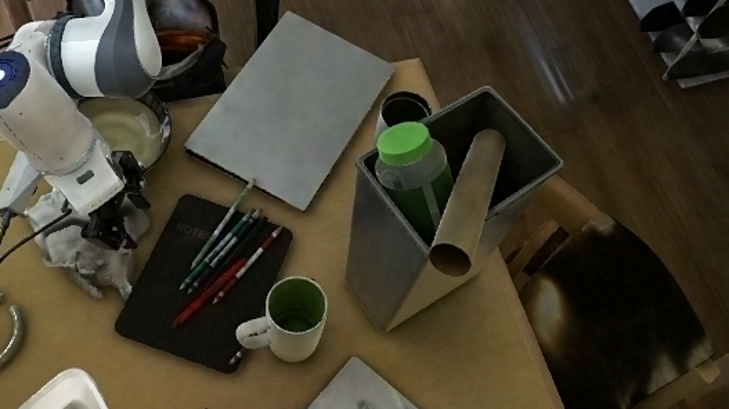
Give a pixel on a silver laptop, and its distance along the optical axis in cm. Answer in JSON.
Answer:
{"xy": [310, 97], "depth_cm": 137.5}

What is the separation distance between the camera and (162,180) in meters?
1.29

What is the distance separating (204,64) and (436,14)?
1347mm

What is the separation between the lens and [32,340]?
1147 millimetres

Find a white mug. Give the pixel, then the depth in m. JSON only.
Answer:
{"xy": [300, 328], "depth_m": 1.194}

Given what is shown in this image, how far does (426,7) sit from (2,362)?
1.83m

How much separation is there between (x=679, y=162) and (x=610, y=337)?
4.210 ft

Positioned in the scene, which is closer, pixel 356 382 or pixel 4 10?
pixel 356 382

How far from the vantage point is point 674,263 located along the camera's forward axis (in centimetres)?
222.4

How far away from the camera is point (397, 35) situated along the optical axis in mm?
2493

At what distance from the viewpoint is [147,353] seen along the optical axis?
1158 millimetres

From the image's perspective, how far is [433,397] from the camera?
117.6 centimetres

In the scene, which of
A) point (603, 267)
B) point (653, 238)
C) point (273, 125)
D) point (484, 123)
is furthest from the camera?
point (653, 238)

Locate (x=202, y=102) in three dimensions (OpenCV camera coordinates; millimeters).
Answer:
(-283, -178, 1372)

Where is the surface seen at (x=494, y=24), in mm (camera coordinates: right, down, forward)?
(426, -591, 2563)

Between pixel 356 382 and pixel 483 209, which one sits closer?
pixel 483 209

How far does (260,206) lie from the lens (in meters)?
1.29

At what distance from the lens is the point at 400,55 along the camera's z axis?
2.46 m

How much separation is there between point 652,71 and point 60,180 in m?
2.10
